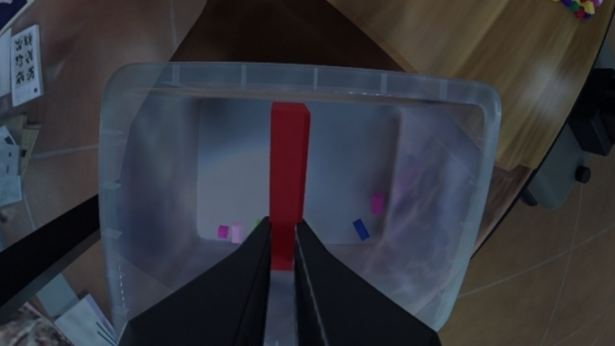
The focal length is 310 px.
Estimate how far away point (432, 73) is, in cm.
22.8
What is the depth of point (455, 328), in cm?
80.6
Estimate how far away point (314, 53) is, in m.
0.244
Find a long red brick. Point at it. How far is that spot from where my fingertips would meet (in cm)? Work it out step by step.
Where the fingertips would meet: at (283, 229), depth ≈ 11.5 cm
Long red brick: at (294, 168), depth ≈ 9.5 cm
Forward = object depth − fingertip depth = 9.5 − 11.5 = -2.0 cm
Right of the fingertips ≈ 0.5 cm
Down from the fingertips ≈ -2.6 cm
Straight-line distance = √(forward² + right² + down²) = √((-2.0)² + 0.5² + (-2.6)²) = 3.3 cm
